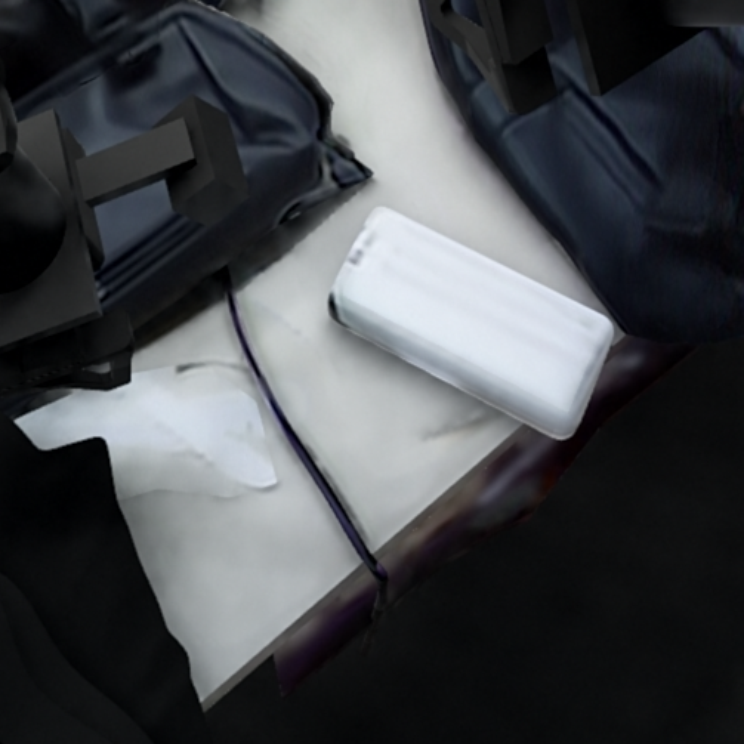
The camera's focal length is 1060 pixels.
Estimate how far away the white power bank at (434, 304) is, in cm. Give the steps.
Real size ≈ 15.0 cm
Edge pixels: (345, 260), (594, 384)
Apparent size = √((594 − 345)² + (384 − 260)²) = 278 px
Depth = focal length × real size / apparent size = 1060 × 15.0 / 278 = 57.2 cm
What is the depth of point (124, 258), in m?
0.589
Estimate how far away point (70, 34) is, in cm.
60.2
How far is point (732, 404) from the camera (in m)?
1.378
